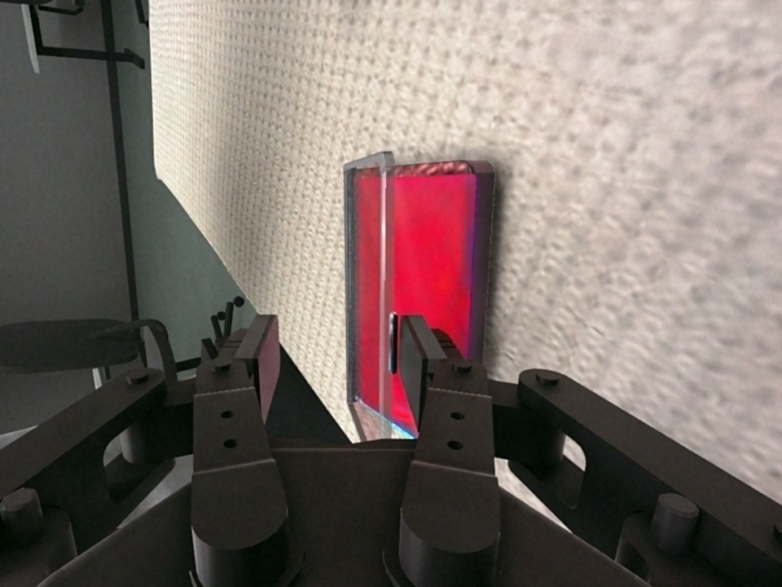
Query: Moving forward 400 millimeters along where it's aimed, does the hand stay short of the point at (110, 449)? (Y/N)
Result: N
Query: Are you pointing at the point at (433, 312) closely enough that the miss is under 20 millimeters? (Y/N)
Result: N
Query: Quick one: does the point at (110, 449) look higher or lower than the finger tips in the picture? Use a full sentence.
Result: In the picture, the point at (110, 449) appears lower than the finger tips.
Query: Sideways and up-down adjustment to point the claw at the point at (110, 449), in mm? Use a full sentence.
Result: To line the gripper up with the point at (110, 449), it should move 200 millimeters left and 193 millimeters down.
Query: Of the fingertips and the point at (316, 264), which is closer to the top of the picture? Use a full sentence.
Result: The point at (316, 264) is nearer the top of the picture than the fingertips.
